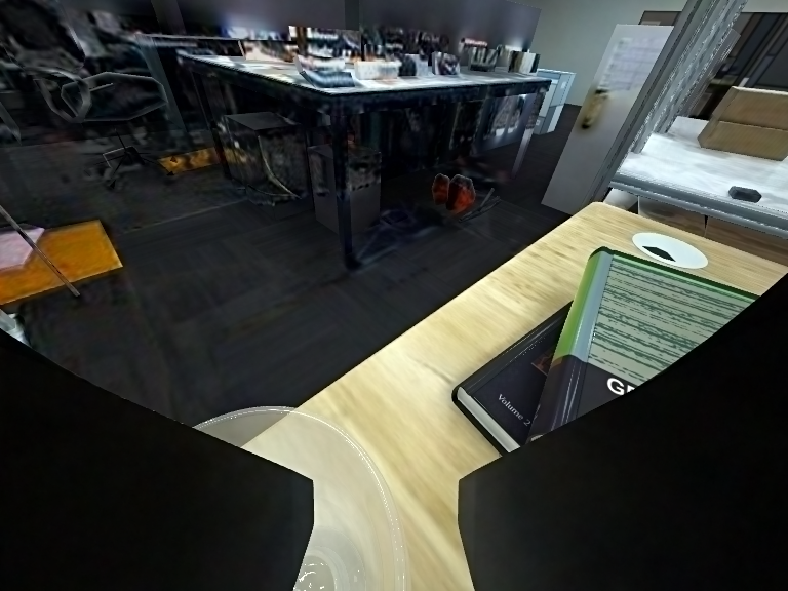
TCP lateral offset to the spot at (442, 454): right: 0.037 meters
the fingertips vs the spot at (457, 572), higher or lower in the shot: higher
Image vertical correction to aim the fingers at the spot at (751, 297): up
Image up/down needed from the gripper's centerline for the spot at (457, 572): down
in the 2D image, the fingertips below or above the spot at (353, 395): below
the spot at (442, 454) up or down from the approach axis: down
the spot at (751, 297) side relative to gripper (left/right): right
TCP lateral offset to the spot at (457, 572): right: 0.037 meters
